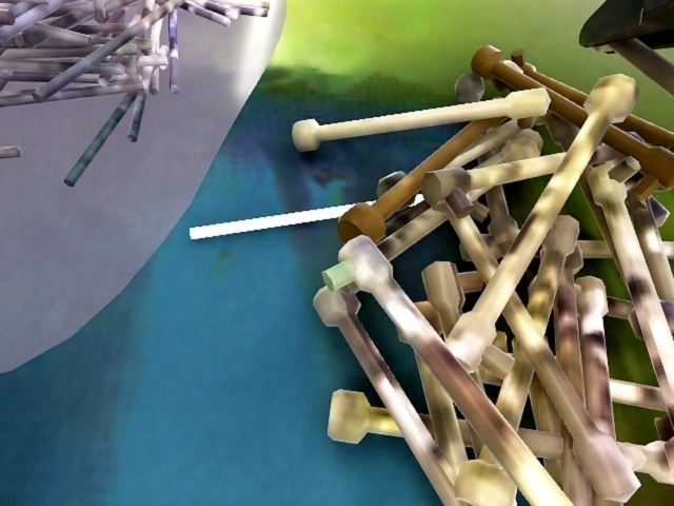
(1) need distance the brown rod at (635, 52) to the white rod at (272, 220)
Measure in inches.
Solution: 4.6 inches
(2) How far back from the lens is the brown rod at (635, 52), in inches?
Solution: 4.9 inches
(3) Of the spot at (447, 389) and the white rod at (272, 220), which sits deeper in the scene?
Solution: the white rod at (272, 220)
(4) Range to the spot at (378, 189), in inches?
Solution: 5.2 inches
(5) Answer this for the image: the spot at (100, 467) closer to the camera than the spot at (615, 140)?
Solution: yes
